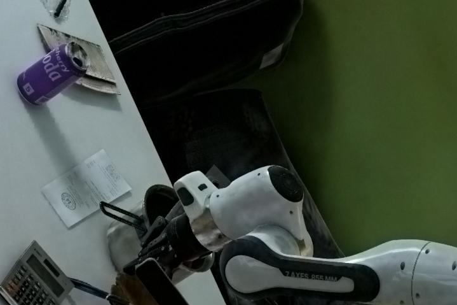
### Ignore everything else; how wide is the purple soda can at [64, 56]?
Something like 0.06 m.

### How much distance separates the camera from the white paper sheet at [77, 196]?
4.60 m from the camera.

### The purple soda can at [64, 56] — how long is it?
I'd guess 0.13 m.

